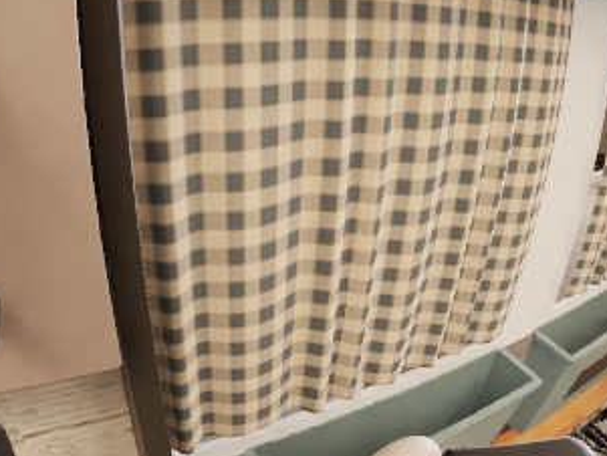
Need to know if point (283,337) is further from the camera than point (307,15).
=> Yes
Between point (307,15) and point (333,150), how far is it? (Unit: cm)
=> 6.2 cm
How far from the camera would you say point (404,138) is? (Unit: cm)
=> 25.3 cm
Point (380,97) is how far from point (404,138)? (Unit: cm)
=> 3.1 cm
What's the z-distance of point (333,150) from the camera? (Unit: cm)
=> 23.0 cm
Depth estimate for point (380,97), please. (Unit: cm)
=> 23.0 cm
